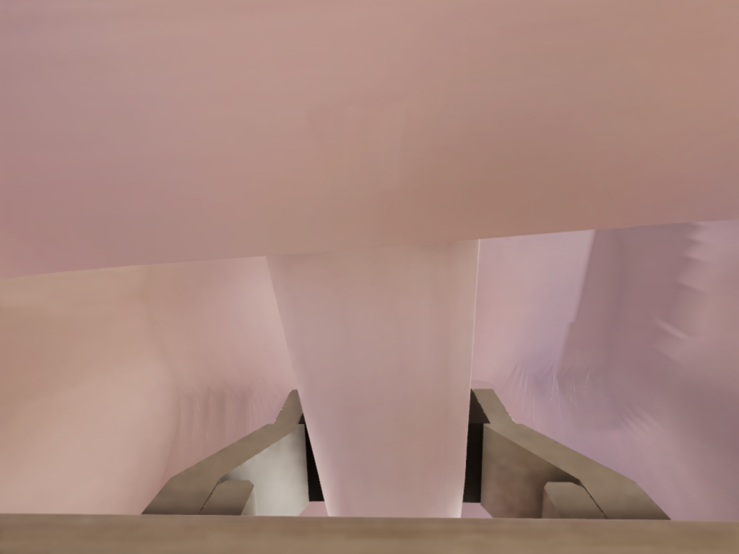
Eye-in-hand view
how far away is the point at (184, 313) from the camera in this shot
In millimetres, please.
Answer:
93 millimetres
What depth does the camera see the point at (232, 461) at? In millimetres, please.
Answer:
59 millimetres
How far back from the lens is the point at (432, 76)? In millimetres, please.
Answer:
31 millimetres
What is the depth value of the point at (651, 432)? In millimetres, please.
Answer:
90 millimetres
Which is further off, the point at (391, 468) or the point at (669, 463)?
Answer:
the point at (669, 463)
